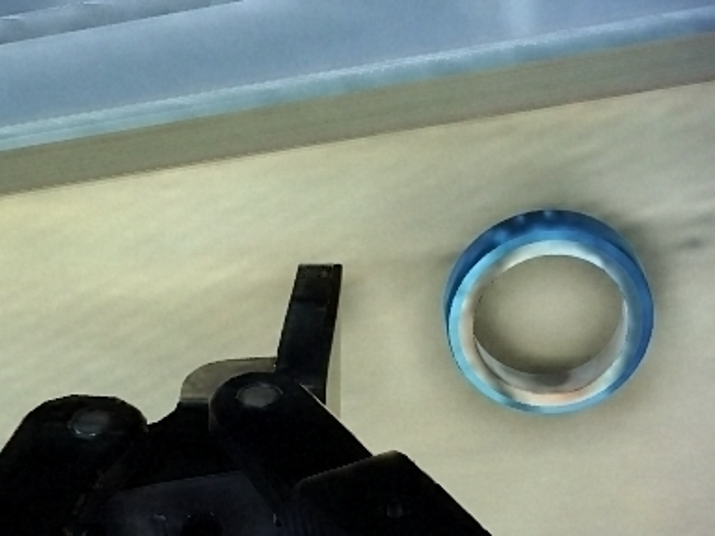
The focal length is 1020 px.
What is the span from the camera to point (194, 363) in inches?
7.63

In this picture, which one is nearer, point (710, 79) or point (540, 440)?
point (710, 79)

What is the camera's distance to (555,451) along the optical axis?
19.9 centimetres

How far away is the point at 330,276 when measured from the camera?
15.2cm

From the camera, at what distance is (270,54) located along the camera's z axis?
0.824 feet

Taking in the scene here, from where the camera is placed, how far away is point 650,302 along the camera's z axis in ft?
0.581

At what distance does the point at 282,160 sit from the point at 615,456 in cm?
8.7

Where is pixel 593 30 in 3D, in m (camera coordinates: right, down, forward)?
(0.050, -0.050, 0.216)

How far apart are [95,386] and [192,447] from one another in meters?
0.085

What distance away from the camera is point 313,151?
0.176m

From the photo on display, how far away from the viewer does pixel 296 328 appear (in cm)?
13.7

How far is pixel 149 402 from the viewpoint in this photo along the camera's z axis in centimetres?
19.8

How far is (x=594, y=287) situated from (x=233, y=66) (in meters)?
0.109

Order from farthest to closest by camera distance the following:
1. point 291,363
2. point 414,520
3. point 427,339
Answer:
point 427,339, point 291,363, point 414,520

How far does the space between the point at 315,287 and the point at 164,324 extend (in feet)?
0.171

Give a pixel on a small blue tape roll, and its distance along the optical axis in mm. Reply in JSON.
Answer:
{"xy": [619, 363], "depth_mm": 182}

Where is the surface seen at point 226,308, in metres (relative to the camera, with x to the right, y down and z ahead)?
(-0.024, 0.007, 0.189)

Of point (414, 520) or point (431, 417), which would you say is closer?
point (414, 520)
